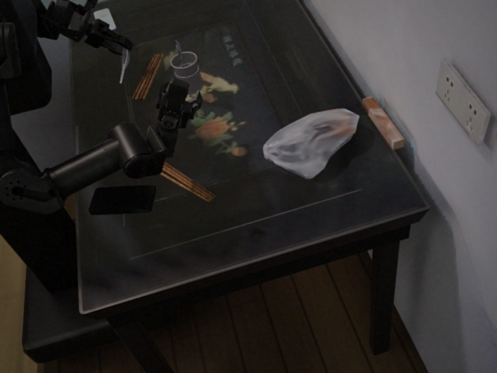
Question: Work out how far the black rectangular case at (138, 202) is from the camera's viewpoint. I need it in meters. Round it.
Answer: 1.4 meters

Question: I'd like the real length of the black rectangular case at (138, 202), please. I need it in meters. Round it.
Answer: 0.2 meters

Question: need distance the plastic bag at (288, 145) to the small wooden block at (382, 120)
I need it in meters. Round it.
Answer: 0.3 meters

